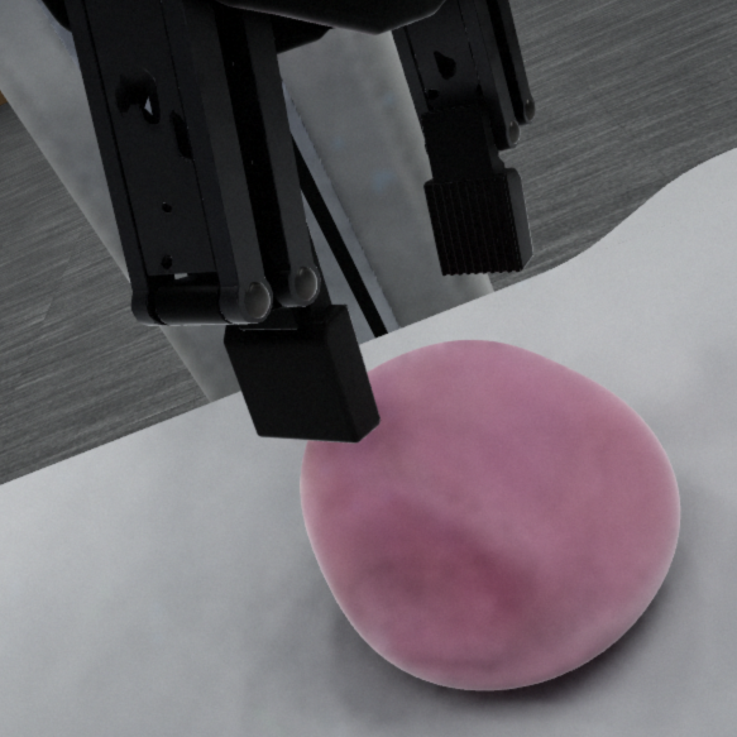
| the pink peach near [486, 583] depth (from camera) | 15.0 centimetres |
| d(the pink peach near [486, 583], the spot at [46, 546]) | 15.2 centimetres |
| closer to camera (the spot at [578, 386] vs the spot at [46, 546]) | the spot at [578, 386] |
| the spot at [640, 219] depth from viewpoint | 26.0 centimetres |
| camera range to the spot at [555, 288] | 25.0 centimetres |
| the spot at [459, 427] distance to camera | 15.2 centimetres |
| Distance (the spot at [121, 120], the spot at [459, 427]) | 7.5 centimetres |
